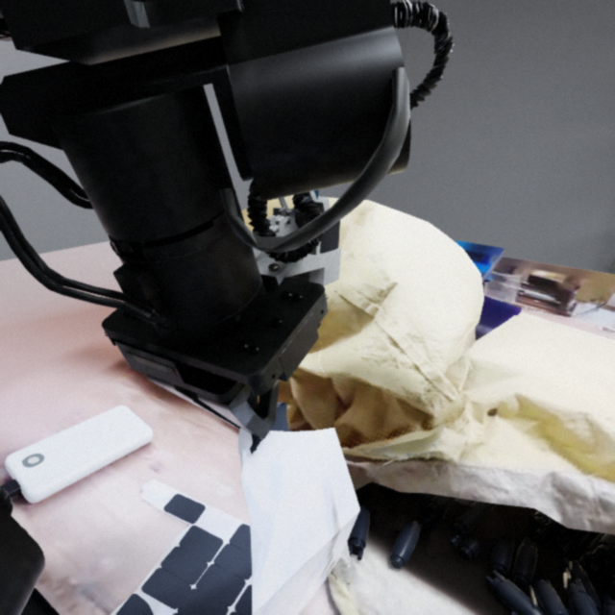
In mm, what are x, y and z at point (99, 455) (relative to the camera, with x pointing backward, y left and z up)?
(-547, 240, -170)

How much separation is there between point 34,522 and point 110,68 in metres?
0.476

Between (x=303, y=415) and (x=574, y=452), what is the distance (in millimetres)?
287

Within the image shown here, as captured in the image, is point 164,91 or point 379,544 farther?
point 379,544

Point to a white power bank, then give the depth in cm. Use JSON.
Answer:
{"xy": [71, 454], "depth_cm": 54.5}

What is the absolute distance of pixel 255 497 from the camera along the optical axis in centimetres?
29.5

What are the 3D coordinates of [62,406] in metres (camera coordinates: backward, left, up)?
(-0.651, 0.336, -0.136)

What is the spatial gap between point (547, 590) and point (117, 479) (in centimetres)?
44.6

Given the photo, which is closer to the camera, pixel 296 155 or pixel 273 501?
pixel 296 155

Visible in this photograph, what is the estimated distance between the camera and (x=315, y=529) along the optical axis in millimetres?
338

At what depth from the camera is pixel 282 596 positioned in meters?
0.324

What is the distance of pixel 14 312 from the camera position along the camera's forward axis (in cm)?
90.6

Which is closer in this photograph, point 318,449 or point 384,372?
point 318,449

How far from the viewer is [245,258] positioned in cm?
21.0

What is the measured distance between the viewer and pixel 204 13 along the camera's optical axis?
15.0 cm

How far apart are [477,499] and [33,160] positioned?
43.0 cm

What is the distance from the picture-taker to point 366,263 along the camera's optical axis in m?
0.551

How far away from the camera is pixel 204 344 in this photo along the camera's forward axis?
0.217 m
